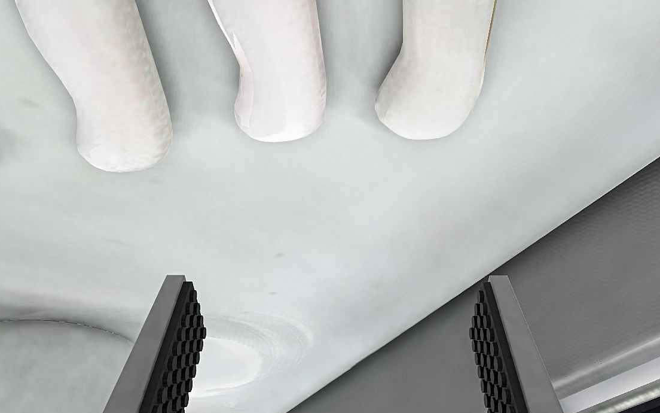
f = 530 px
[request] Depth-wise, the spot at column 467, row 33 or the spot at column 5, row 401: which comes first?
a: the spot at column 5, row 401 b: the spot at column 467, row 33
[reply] b
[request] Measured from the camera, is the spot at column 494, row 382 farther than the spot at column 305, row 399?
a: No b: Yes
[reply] a
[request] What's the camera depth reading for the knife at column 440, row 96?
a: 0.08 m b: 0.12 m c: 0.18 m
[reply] c
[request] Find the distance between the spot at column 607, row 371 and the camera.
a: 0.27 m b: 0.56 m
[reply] a
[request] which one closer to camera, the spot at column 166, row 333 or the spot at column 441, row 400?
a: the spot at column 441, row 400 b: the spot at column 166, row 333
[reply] b
